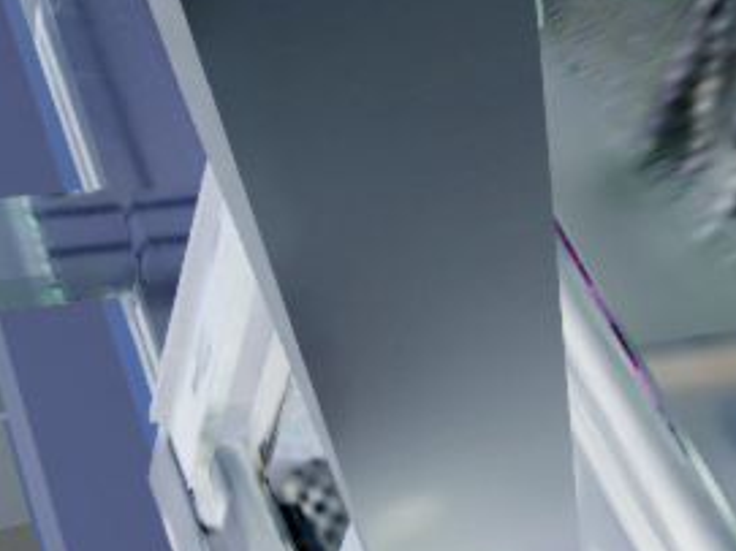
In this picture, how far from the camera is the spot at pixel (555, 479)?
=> 18.1 cm
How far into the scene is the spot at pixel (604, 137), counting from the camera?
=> 34.5 cm
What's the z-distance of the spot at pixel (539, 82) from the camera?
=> 12.8 cm
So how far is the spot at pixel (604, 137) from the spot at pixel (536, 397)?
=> 18.7 cm
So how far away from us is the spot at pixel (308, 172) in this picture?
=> 12.7 cm
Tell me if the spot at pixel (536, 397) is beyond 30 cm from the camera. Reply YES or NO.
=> NO
